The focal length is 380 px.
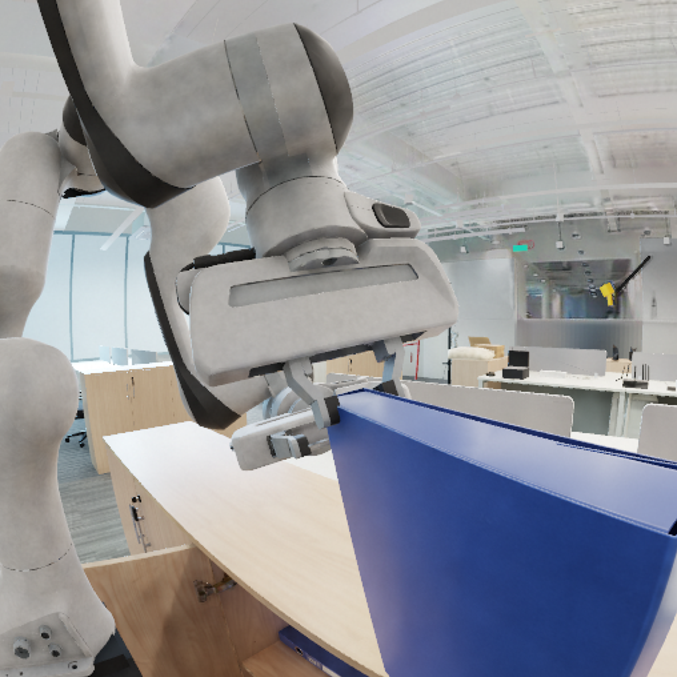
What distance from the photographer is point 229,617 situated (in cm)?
67.3

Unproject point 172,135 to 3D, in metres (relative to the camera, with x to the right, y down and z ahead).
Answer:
(-0.100, -0.121, 0.190)

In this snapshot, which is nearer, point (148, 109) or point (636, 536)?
point (636, 536)

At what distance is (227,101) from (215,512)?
0.798 metres

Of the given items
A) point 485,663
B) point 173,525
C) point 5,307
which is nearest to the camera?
point 485,663

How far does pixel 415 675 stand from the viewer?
0.212 meters

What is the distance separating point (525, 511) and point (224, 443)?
51.07 inches

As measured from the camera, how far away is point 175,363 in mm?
452

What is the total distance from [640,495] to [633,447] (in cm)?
186.7

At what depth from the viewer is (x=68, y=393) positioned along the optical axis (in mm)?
291

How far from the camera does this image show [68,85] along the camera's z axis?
0.142 m

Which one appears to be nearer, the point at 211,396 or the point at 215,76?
the point at 215,76

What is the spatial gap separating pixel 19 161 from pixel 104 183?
22.7 cm

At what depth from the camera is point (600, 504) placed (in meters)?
0.076

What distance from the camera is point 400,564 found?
195 millimetres

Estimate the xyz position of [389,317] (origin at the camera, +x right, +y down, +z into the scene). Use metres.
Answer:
(0.036, -0.015, 0.263)

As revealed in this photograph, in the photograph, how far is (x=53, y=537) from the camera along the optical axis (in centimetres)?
29.9
